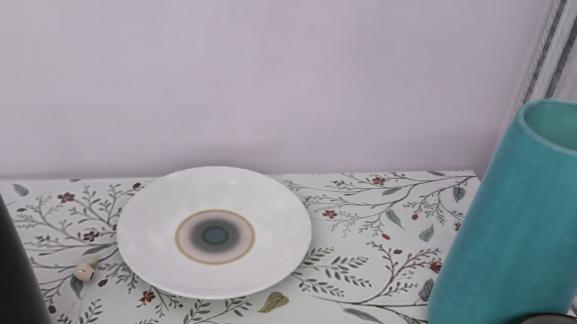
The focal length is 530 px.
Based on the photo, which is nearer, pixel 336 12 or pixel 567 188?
pixel 567 188

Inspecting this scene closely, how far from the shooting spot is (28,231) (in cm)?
54.3

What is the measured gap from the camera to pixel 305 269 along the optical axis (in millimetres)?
532

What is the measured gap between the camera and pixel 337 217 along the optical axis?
0.60 metres

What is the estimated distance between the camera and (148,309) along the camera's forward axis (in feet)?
1.56

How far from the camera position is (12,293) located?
0.32 metres

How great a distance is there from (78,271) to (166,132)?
195mm

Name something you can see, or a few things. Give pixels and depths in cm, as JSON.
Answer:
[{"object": "teal vase", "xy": [549, 143], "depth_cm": 34.3}, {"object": "round white plate", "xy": [186, 254], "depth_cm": 52.4}]

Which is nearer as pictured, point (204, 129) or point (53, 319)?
point (53, 319)

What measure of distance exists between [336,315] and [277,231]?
0.364ft

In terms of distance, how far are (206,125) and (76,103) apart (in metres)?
0.15

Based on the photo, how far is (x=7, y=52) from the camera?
0.53m

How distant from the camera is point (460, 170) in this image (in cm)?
69.3

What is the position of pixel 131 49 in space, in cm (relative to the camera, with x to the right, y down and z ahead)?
(-16.5, -11.8, 55.0)

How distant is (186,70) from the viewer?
1.878ft

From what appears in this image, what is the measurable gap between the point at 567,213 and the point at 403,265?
0.705 ft

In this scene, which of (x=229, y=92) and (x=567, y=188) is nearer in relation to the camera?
(x=567, y=188)

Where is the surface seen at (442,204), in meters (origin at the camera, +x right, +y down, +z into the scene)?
(0.178, 0.049, 0.634)
